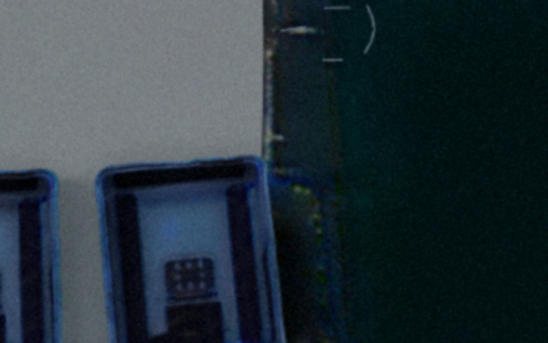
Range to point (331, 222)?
1.25 m.
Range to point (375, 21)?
1.29 m.
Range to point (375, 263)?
1.25 m.
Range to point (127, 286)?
1.24 m.
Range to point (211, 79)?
1.28 m.
